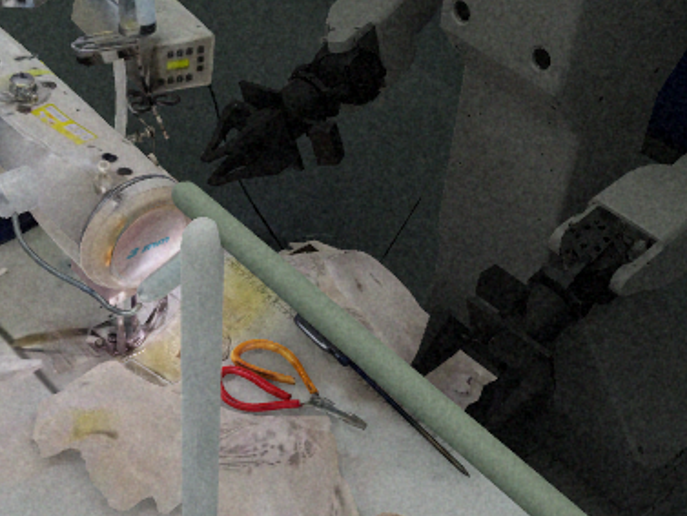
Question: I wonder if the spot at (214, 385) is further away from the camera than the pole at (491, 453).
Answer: yes

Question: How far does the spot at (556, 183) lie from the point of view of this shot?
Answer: around 1.48 meters

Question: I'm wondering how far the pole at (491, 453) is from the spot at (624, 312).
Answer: around 1.56 meters

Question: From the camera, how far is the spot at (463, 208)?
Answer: around 1.63 meters

